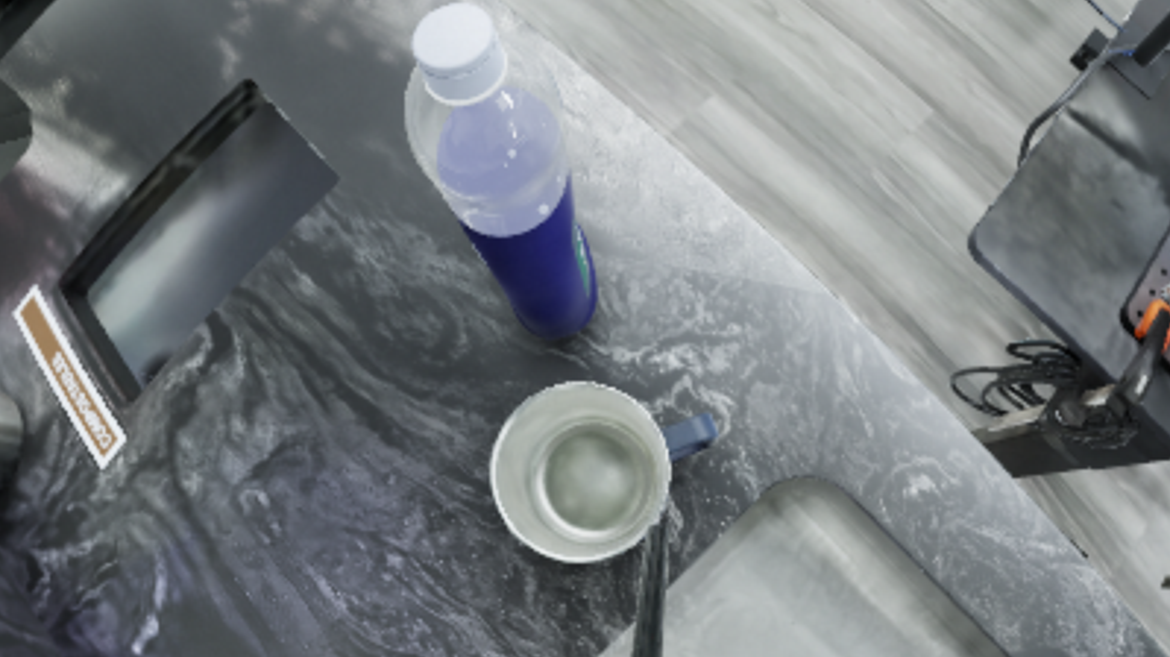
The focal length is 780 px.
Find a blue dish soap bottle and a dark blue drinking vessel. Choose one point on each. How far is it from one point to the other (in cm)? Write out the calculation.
Blue dish soap bottle: pixel (529, 250), depth ~ 33.4 cm
Dark blue drinking vessel: pixel (570, 482), depth ~ 45.8 cm
Gap in the image plane ~ 11.3 cm
Depth gap = 45.8 - 33.4 = 12.4 cm
Straight-line distance = sqrt(gap in the image plane**2 + depth gap**2) = sqrt(11.3**2 + 12.4**2) = 16.8 cm
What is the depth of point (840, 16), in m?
1.50
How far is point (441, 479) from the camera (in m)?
0.48
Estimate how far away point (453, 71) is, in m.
0.23
